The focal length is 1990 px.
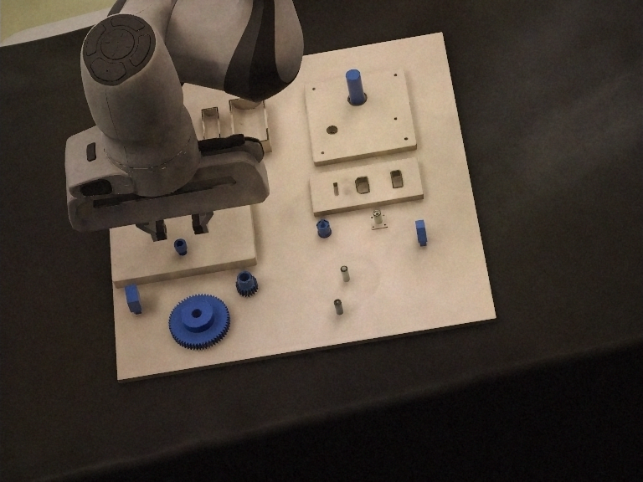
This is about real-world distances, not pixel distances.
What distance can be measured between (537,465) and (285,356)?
290 millimetres

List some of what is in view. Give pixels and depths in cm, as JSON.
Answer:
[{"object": "large blue gear", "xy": [192, 320], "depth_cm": 199.9}, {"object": "small blue gear", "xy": [246, 279], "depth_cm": 203.4}, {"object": "blue cylinder", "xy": [356, 86], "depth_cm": 212.4}]

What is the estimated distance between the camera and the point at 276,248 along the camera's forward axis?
206.2 centimetres

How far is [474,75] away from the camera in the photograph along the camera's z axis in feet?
7.115

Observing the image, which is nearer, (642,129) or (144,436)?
(144,436)

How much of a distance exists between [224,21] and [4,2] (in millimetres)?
1608

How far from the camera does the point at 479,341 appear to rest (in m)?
1.967

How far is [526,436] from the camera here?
2.013 m

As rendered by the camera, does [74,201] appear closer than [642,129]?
Yes

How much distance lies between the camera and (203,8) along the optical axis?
72.81 inches

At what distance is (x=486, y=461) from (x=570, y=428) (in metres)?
0.092

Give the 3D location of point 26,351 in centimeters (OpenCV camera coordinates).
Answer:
(-30.3, 11.4, 203.9)

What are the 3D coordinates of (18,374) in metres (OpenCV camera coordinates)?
(-0.309, 0.136, 2.024)

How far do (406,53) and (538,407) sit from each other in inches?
17.42

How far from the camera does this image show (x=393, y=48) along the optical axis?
7.207ft

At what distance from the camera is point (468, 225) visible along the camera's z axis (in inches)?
80.52

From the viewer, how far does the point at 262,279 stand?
2.042 meters
